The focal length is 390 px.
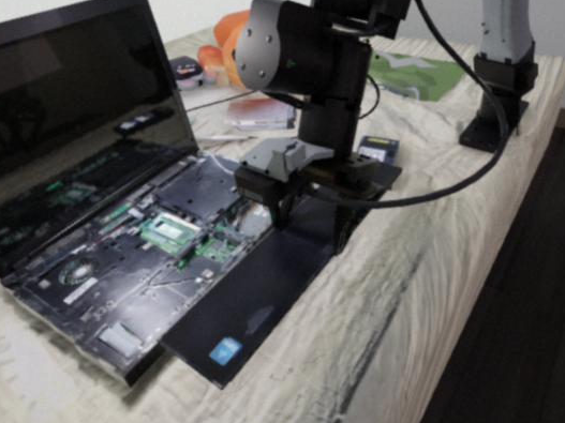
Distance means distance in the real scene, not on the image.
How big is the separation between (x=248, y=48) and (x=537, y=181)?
1.30 m

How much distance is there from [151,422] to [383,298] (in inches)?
9.77

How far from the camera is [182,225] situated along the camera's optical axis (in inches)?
21.63

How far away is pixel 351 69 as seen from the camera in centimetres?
33.5

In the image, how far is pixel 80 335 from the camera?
1.411 feet

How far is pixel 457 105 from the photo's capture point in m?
0.74

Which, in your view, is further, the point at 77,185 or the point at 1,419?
the point at 77,185

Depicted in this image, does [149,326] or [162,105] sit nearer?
[149,326]

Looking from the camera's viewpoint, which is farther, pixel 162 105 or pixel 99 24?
pixel 162 105

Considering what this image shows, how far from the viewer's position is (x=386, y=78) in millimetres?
865

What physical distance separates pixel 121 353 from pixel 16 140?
0.28m

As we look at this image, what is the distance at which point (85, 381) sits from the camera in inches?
16.22

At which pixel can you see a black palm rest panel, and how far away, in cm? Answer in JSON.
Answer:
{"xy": [203, 338], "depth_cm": 34.6}

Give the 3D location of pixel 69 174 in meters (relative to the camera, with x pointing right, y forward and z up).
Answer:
(-0.277, 0.539, 0.051)

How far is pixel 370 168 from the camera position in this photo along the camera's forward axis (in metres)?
0.37

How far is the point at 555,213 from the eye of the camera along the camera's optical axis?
1140 millimetres

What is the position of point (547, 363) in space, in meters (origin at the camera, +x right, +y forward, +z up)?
(0.565, 0.826, -0.322)

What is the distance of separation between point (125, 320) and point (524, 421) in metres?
0.76
